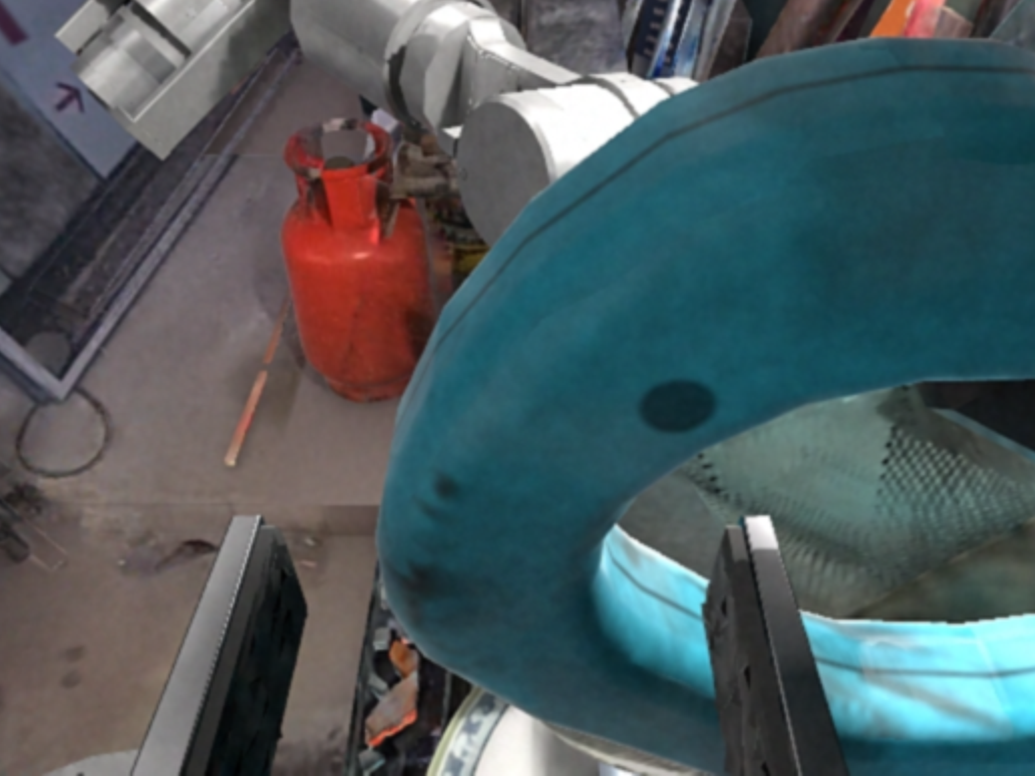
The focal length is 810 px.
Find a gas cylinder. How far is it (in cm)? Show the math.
Position in the image: (382, 287)
Edges: (328, 120), (386, 400)
Size in the image = sqrt((386 - 328)^2 + (400 - 120)^2) = 286 px
Physical size: about 60.0 cm
Distance from the camera = focal length * physical size / size in the image = 810 * 60.0 / 286 = 169.9 cm
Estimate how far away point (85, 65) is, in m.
0.463
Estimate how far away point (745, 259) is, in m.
0.077
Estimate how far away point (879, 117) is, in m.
0.074
